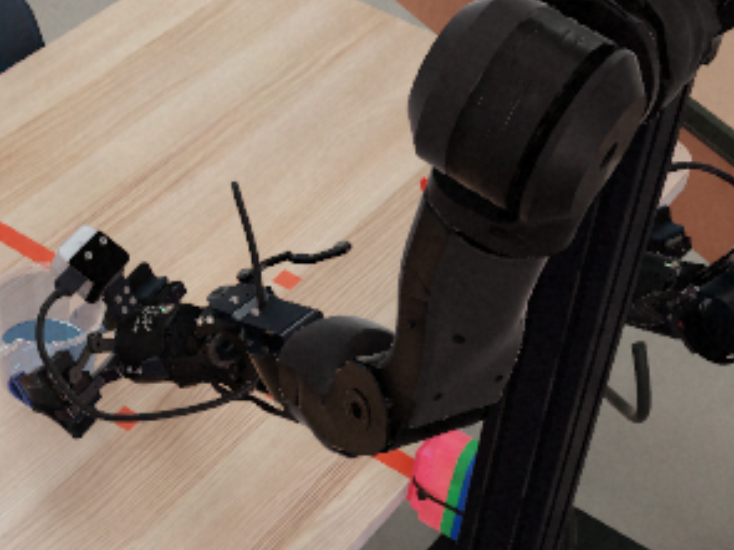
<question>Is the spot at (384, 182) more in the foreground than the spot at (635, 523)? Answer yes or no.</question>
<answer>yes</answer>
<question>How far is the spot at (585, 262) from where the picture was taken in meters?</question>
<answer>1.00</answer>
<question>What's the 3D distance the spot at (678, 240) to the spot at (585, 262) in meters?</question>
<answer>0.30</answer>
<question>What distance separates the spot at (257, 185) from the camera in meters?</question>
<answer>1.50</answer>
